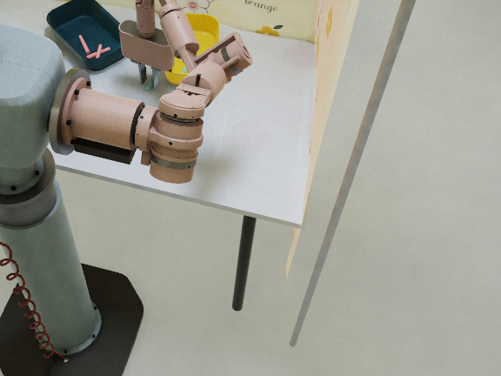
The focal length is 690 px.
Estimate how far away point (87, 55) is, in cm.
201.1
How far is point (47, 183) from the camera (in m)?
1.53
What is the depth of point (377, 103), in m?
1.31
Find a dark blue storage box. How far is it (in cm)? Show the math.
Location: (60, 23)
Edges: (69, 52), (108, 12)
Apparent size = sqrt((108 - 69)^2 + (52 - 12)^2) = 56 px
Actual size ≈ 16.6 cm
Distance = focal length * actual size / apparent size = 690 * 16.6 / 56 = 204.5 cm
